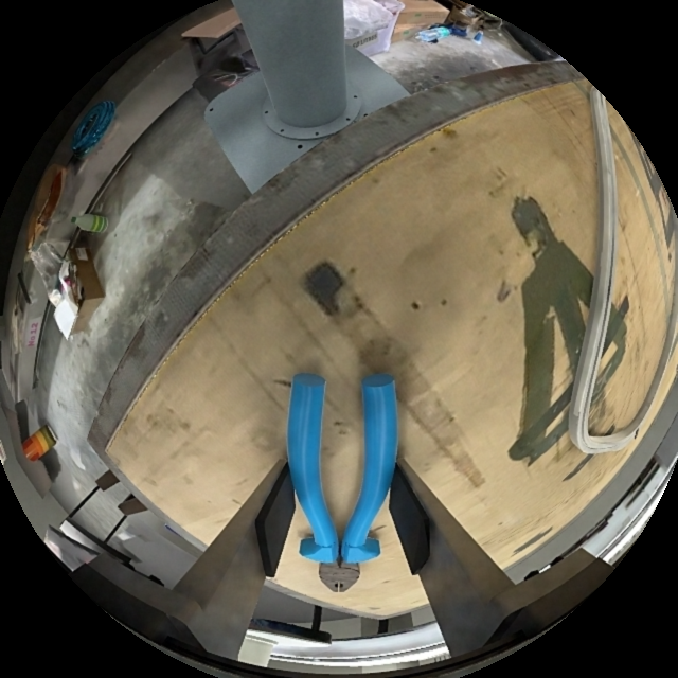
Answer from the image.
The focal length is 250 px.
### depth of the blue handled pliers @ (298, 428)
Roughly 3.6 inches

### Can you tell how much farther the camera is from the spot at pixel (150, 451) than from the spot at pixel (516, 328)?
Roughly 0.8 inches

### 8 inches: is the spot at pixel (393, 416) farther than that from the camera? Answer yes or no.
No

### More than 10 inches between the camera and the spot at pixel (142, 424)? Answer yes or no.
No

